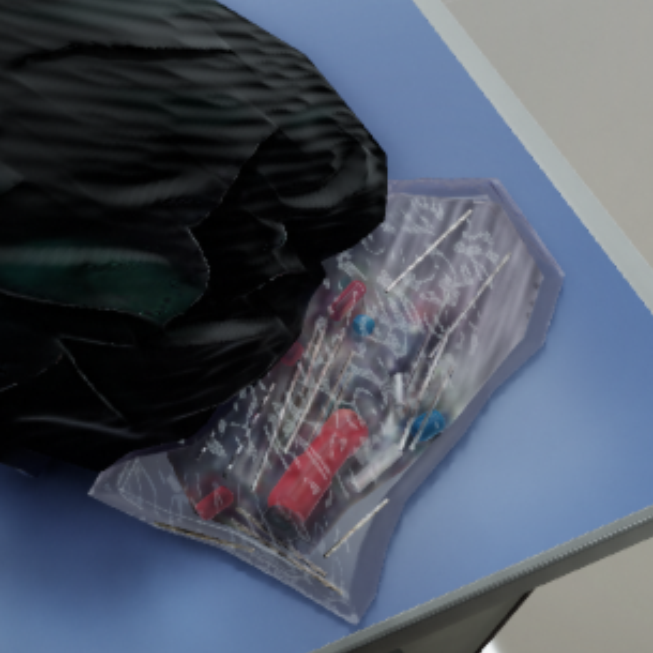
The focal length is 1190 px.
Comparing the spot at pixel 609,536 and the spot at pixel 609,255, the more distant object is the spot at pixel 609,255.
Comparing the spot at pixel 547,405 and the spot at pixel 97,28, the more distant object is the spot at pixel 97,28.
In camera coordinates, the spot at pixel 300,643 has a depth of 53 centimeters.
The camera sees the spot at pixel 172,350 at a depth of 52 centimeters.
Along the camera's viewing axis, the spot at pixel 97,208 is 56 centimeters out.
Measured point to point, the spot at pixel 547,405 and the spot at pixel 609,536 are 8 centimeters apart.
